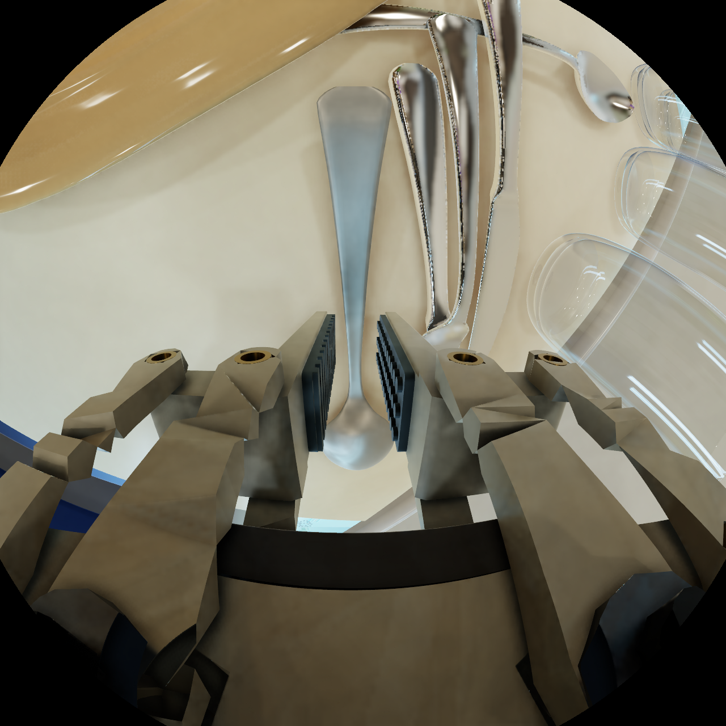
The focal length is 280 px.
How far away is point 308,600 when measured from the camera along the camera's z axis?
0.045 ft

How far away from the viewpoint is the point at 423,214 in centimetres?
9.5

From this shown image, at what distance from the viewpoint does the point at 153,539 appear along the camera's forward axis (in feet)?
0.042

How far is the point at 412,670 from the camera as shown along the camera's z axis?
0.9cm

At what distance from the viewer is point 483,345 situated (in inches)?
5.93

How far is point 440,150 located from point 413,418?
0.308 ft

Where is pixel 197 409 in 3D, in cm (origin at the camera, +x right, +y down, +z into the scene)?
(-2.6, 0.7, 4.0)

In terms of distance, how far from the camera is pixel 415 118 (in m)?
0.071

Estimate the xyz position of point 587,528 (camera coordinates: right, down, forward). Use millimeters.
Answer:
(15, 11, 13)

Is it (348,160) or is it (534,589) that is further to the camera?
(348,160)

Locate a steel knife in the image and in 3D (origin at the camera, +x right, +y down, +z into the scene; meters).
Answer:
(504,212), at (0.059, -0.062, 0.096)

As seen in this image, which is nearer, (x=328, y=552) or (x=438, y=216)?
(x=328, y=552)

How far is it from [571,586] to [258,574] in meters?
0.020

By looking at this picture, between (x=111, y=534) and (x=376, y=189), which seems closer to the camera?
(x=111, y=534)

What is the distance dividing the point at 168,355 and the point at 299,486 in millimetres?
34

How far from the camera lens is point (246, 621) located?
12 mm

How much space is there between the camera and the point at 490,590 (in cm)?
1.4
